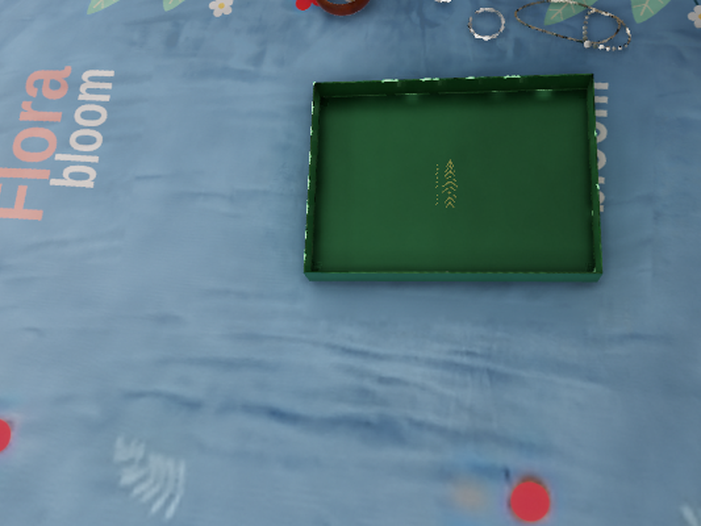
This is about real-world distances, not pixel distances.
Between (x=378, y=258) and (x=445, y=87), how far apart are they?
0.21 metres

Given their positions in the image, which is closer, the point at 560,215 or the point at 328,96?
the point at 560,215

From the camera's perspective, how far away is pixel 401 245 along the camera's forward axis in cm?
86.5

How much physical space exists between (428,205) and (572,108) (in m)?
0.19

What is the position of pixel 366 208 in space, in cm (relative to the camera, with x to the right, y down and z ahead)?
(1.7, -6.0, 88.1)

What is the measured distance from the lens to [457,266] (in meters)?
0.85

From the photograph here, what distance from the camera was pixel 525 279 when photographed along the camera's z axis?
83.1cm

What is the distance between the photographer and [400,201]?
0.88 m

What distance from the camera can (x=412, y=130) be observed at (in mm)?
898

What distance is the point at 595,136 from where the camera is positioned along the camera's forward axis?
2.741 feet

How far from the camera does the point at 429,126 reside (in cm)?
89.7

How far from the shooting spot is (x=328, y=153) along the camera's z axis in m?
0.91

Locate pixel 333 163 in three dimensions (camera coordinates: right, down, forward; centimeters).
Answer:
(-1.9, -11.1, 90.0)

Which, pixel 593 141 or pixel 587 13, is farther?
pixel 587 13

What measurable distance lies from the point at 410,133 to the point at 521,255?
0.18m

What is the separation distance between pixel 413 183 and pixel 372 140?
0.07 m

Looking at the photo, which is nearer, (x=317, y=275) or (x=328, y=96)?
(x=317, y=275)
